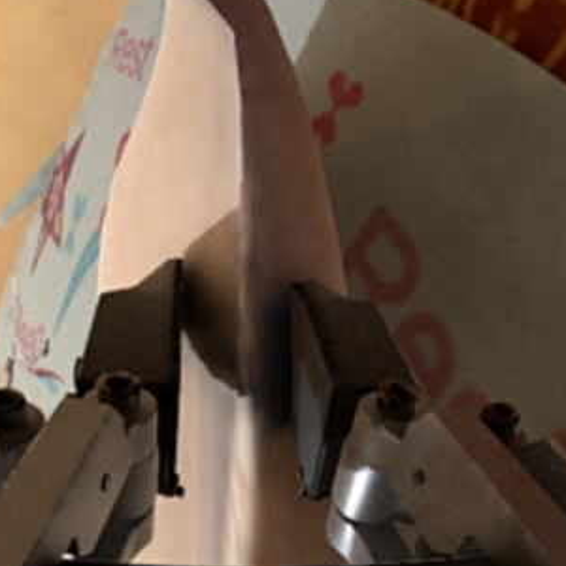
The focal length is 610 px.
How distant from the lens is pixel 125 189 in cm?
18.6

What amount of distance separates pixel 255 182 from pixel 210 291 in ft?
0.07

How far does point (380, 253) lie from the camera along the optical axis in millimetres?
293

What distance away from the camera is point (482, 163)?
24.9cm

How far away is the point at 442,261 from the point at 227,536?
19.0cm

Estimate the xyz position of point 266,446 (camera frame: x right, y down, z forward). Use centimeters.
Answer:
(-0.2, 2.7, 9.8)

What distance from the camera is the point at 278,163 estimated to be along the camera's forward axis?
0.393ft

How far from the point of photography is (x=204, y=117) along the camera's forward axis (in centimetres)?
14.1

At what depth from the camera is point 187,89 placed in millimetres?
150

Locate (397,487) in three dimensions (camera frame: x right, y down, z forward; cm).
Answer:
(1.4, 2.3, 6.7)

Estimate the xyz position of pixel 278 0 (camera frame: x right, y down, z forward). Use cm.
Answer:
(0.3, -20.0, 40.5)

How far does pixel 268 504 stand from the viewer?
96 mm

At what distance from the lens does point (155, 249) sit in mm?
149

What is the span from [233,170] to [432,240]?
16.7cm

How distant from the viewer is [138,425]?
0.214 ft
